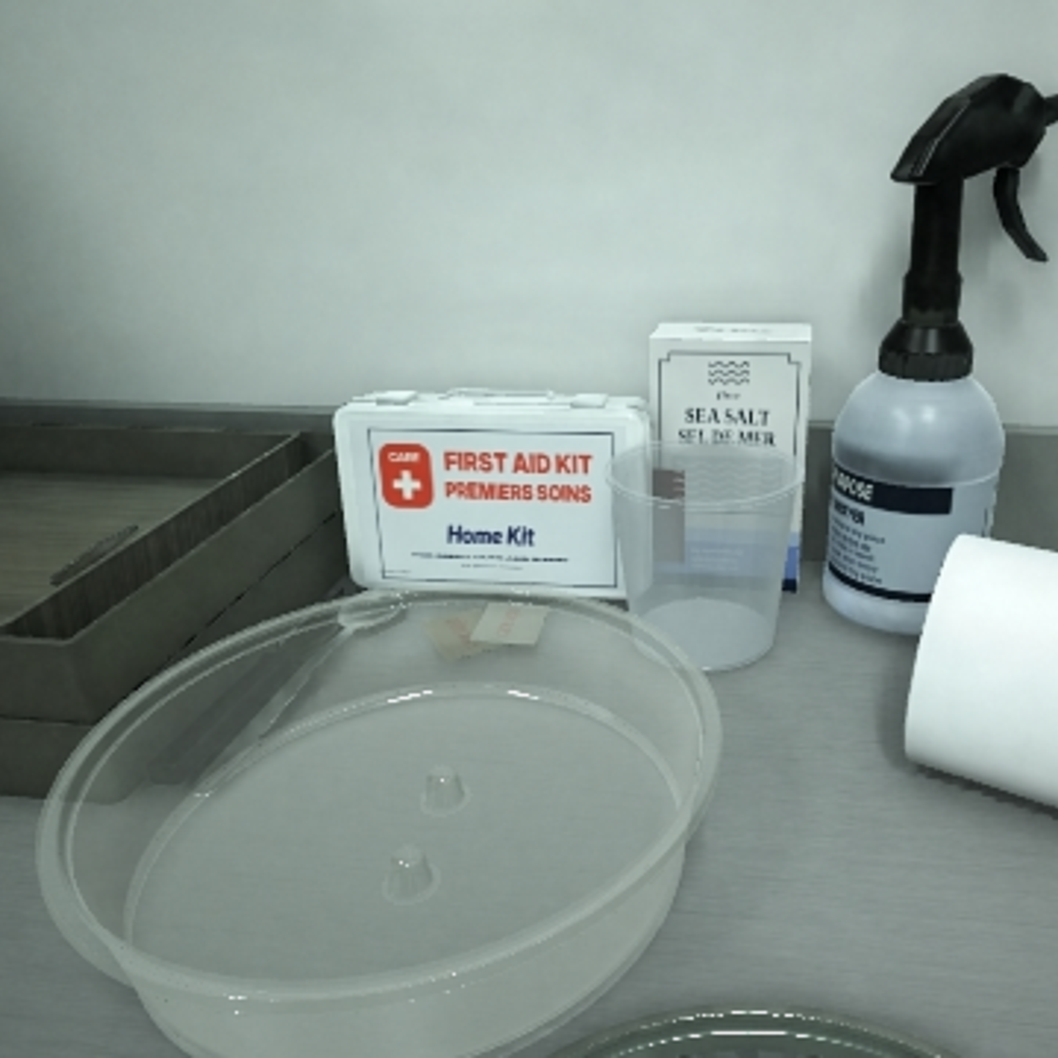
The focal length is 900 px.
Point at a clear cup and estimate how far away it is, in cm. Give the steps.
Position in the image: (718, 521)
Edge pixels: (620, 553), (787, 553)
Apparent size = 787 - 620 = 167 px
True size ≈ 9.5 cm
Distance from the camera = focal length · true size / apparent size = 900 · 9.5 / 167 = 51.2 cm
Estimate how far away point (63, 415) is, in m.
0.691
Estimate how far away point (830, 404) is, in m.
0.625
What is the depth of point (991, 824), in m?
0.403
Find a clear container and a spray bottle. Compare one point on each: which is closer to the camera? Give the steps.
Clear container: pixel (518, 777), depth ≈ 43.0 cm
Spray bottle: pixel (944, 424), depth ≈ 50.4 cm
Depths: 43.0 < 50.4
Closer to the camera: clear container
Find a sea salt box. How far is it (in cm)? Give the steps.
Position in the image: (747, 389)
Edge pixels: (649, 395), (807, 395)
Apparent size = 807 - 649 = 158 px
True size ≈ 9.8 cm
Distance from the camera = focal length · true size / apparent size = 900 · 9.8 / 158 = 55.8 cm
